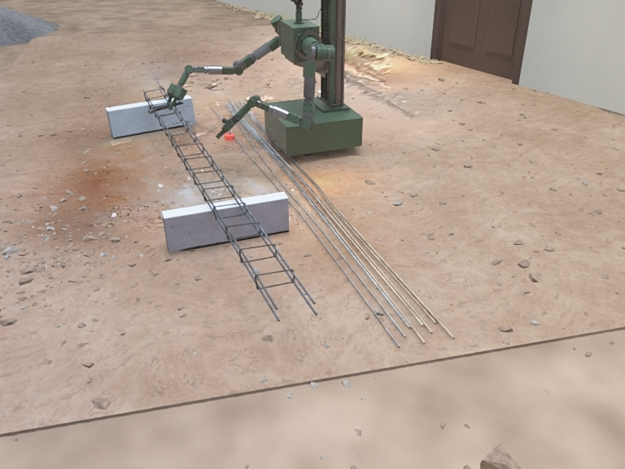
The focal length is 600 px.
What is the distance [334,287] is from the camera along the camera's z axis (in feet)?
8.46

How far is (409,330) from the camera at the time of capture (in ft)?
7.64

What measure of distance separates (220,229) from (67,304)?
760 mm

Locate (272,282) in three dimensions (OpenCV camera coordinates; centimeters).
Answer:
(-17.7, 21.2, 261.3)

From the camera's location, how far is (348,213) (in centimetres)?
317.0

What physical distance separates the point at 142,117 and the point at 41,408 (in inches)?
103.46

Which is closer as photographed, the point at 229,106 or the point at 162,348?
the point at 162,348

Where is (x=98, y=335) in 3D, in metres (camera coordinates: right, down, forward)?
(-0.828, 0.390, 2.311)

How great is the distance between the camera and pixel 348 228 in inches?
119.40

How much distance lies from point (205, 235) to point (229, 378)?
0.92m

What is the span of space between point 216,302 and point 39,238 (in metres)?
1.09

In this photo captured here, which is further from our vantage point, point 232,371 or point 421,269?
point 421,269

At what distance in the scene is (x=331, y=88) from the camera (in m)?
3.79

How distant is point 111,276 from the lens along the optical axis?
2663mm

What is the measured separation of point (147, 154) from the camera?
3.90 meters

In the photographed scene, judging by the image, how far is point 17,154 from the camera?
3.91 m

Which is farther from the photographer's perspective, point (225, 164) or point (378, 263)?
point (225, 164)
